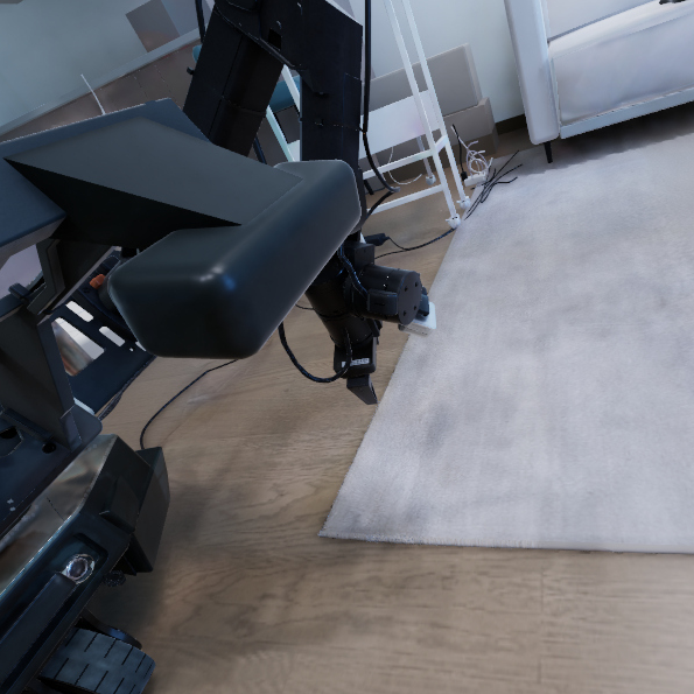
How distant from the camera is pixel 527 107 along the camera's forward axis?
1.50 meters

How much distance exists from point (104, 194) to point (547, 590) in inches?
21.69

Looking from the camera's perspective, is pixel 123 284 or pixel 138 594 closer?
pixel 123 284

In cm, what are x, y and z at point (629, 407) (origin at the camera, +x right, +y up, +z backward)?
(43.8, -9.5, -58.7)

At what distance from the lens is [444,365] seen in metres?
0.89

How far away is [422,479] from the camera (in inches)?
26.64

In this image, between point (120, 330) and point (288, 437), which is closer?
point (120, 330)

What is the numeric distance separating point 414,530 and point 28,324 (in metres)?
0.51

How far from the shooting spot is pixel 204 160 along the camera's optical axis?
0.15m

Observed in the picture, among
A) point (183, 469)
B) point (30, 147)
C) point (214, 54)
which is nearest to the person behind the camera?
point (30, 147)

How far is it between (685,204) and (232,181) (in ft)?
4.21

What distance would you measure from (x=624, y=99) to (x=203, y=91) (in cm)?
151.5

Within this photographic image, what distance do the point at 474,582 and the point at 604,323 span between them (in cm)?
54.2

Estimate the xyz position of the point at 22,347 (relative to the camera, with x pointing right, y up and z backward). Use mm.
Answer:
(-167, -1, -288)

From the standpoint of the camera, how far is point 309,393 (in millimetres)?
1054

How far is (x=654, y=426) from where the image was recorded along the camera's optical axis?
0.54m

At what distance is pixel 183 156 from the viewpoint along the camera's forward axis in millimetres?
147

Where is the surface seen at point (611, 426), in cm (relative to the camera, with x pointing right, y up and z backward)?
(40.1, -12.0, -57.8)

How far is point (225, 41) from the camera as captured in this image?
1.451ft

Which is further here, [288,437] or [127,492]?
[288,437]

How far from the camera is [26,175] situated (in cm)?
13.0

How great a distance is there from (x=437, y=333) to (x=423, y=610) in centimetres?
61.1

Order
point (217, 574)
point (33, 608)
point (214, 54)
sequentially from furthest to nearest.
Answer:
point (217, 574)
point (33, 608)
point (214, 54)
